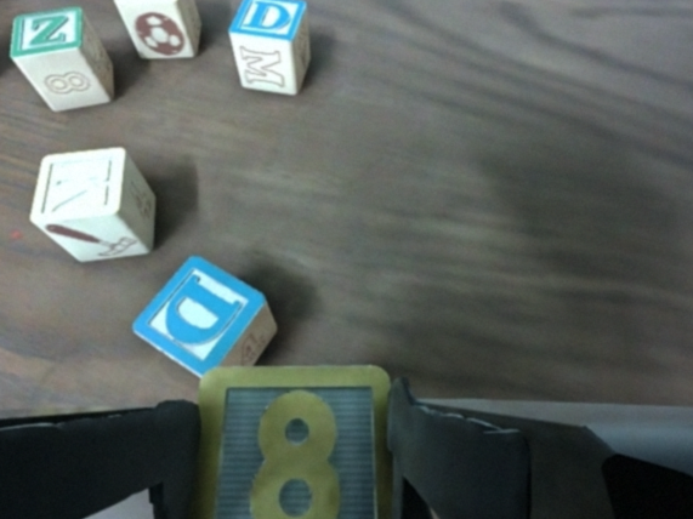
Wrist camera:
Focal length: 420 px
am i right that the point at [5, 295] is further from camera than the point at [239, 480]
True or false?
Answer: true
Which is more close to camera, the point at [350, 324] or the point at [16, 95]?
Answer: point at [350, 324]
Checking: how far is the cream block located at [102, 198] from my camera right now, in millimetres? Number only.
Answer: 147
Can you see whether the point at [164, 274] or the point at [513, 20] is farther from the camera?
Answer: point at [513, 20]
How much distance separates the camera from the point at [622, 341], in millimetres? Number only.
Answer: 159
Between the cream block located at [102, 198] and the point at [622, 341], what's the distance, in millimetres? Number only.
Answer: 196
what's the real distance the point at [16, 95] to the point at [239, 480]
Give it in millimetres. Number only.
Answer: 243
